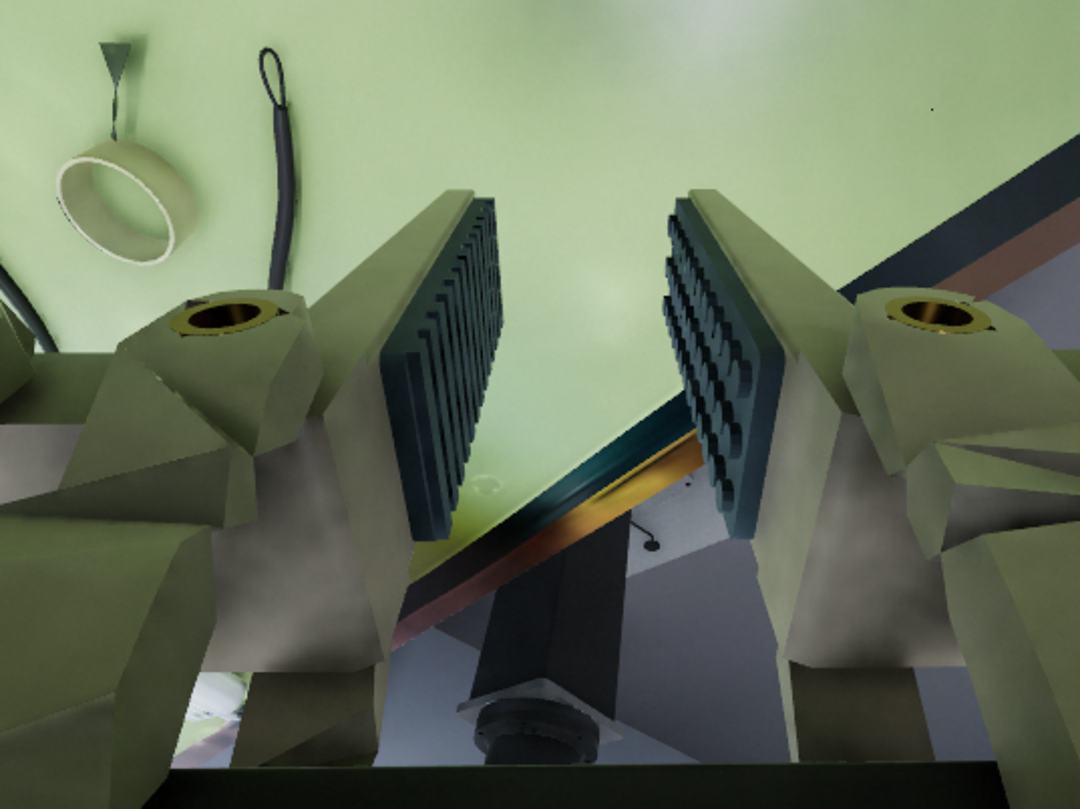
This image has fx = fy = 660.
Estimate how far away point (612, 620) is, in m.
0.807
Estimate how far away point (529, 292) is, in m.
0.281
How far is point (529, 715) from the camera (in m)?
0.665
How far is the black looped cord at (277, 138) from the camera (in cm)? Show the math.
Physical span ≈ 8.7 cm
Opposite edges: (273, 50), (284, 283)
Apparent span = √((284 − 273)² + (283 − 50)²) = 233 px
Depth = focal length × physical span / apparent span = 660 × 8.7 / 233 = 24.6 cm
